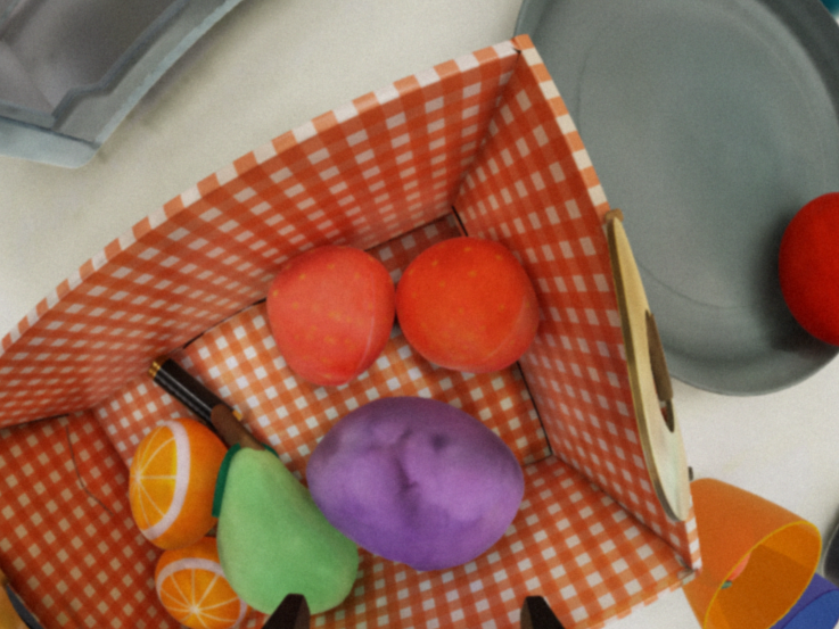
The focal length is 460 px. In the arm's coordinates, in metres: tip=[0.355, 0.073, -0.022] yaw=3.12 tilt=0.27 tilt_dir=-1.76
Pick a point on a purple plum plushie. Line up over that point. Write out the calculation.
Purple plum plushie: at (424, 503)
Spot straight below the gripper: (411, 518)
Error right in the image ≈ 0.005 m
Error up in the image ≈ 0.006 m
Image right, in the arm's axes = (cos(yaw), sin(yaw)) = (cos(3.12), sin(3.12)) = (-1.000, 0.022)
Image up, in the arm's axes = (-sin(yaw), cos(yaw)) = (-0.022, -1.000)
Move = error right * image right + error up * image up = 0.005 * (-1.000, 0.022) + 0.006 * (-0.022, -1.000) = (-0.005, -0.006) m
Target = tip + move = (0.355, 0.073) + (-0.005, -0.006) = (0.350, 0.067) m
Length of the move = sqrt((-0.005)^2 + (-0.006)^2) = 0.008 m
Lined up already (within 0.02 m)? 0.008 < 0.02, so yes
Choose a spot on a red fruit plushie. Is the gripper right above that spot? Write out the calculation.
Red fruit plushie: at (332, 346)
Spot straight below the gripper: (411, 518)
Error right in the image ≈ -0.026 m
Error up in the image ≈ 0.052 m
Image right, in the arm's axes = (cos(yaw), sin(yaw)) = (cos(3.12), sin(3.12)) = (-1.000, 0.022)
Image up, in the arm's axes = (-sin(yaw), cos(yaw)) = (-0.022, -1.000)
Move = error right * image right + error up * image up = -0.026 * (-1.000, 0.022) + 0.052 * (-0.022, -1.000) = (0.025, -0.053) m
Target = tip + move = (0.355, 0.073) + (0.025, -0.053) = (0.380, 0.020) m
Length of the move = sqrt(0.025^2 + (-0.053)^2) = 0.059 m
Lined up (within 0.02 m)? 0.059 >= 0.02, so no
